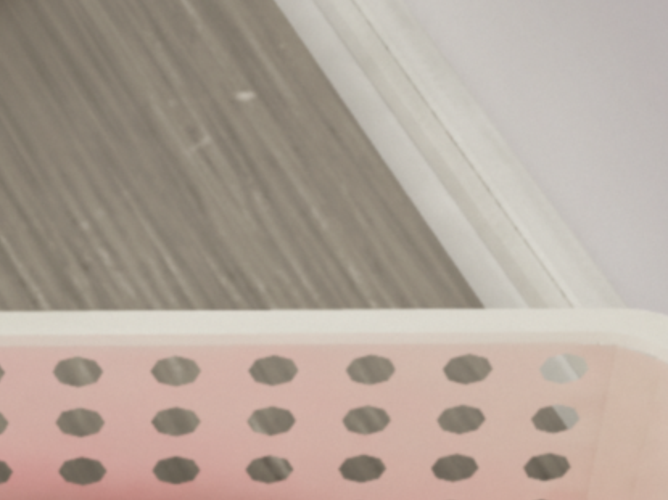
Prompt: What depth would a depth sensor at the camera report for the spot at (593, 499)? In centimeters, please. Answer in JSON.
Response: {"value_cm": 51.8}

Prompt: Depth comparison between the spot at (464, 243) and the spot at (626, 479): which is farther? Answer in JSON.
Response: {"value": "spot at (464, 243)"}

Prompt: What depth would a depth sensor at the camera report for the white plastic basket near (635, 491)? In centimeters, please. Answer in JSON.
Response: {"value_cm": 51.2}

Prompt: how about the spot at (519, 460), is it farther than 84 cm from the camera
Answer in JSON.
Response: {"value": false}

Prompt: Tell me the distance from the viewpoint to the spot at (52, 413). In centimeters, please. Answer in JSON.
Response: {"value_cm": 49.6}

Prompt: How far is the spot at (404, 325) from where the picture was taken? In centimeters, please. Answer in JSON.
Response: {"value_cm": 48.7}

